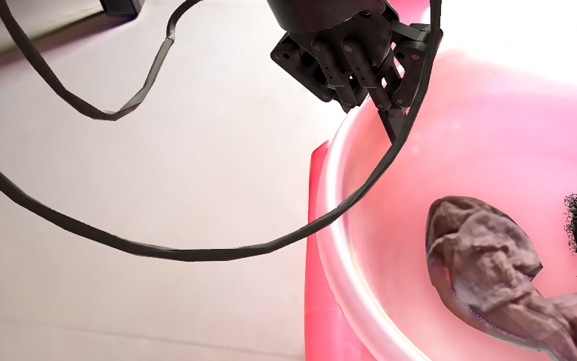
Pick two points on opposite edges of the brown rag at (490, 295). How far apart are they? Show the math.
True span ≈ 8.0 cm
Edges: (464, 322), (535, 250)
Apparent span = √((535 − 464)² + (322 − 250)²) = 101 px
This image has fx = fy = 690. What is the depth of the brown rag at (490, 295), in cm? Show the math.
Depth = focal length × true span ÷ apparent span = 690 × 8.0 ÷ 101 = 54.7 cm
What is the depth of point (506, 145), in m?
0.604
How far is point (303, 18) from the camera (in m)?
0.430
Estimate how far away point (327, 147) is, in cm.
74.6
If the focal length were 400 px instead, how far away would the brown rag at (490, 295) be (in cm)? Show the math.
Depth = focal length × true span ÷ apparent span = 400 × 8.0 ÷ 101 = 31.7 cm
